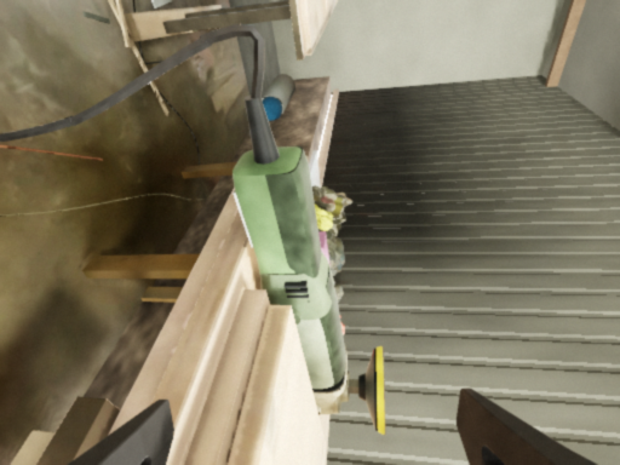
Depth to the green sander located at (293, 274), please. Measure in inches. 10.5
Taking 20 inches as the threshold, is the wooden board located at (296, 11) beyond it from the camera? Yes
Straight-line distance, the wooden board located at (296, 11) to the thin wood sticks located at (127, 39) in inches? 37.6
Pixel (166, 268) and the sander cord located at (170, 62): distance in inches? 41.2
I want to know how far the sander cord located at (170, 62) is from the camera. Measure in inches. 7.6
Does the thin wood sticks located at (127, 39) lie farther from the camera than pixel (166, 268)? Yes
